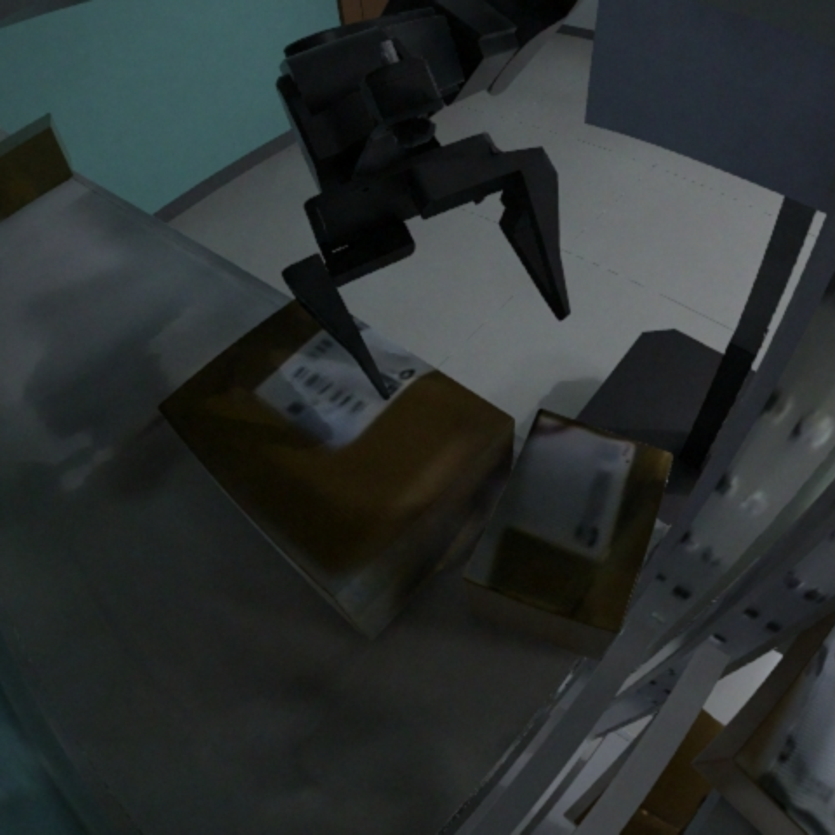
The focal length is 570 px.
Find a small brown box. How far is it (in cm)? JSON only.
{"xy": [550, 552], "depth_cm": 28.3}
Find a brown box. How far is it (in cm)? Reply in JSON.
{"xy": [44, 152], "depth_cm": 70.1}
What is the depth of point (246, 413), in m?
0.32
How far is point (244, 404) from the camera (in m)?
0.33
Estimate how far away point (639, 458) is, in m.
0.31
